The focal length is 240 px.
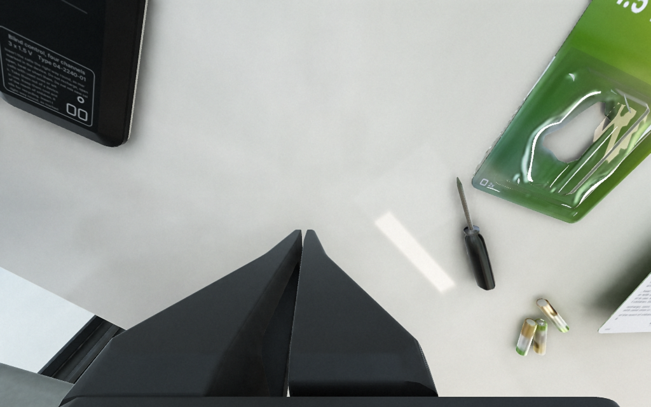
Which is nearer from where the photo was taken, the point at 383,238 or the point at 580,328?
the point at 383,238

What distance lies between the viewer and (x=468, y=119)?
12.3cm

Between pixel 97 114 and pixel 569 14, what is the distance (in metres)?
0.217

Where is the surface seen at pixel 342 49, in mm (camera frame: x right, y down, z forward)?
(8, -71, 109)

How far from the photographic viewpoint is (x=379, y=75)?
114mm

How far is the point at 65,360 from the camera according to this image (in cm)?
42.0

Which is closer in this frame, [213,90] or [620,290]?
[213,90]

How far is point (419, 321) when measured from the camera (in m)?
0.198

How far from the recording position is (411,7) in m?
0.102

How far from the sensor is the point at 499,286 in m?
0.178

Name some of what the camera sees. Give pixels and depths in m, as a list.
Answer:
- black screwdriver (475, 259): 0.155 m
- green battery blister pack (620, 25): 0.102 m

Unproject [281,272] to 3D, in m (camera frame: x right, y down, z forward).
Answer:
(-0.012, 0.019, 0.065)

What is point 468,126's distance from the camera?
0.408ft

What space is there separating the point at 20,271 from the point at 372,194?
26.7 cm

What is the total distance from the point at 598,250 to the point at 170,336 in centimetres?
24.3

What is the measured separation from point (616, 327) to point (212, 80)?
0.319 meters

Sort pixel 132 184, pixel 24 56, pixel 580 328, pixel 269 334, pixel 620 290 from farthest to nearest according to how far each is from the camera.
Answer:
pixel 580 328, pixel 620 290, pixel 132 184, pixel 24 56, pixel 269 334

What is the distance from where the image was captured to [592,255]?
6.41 inches
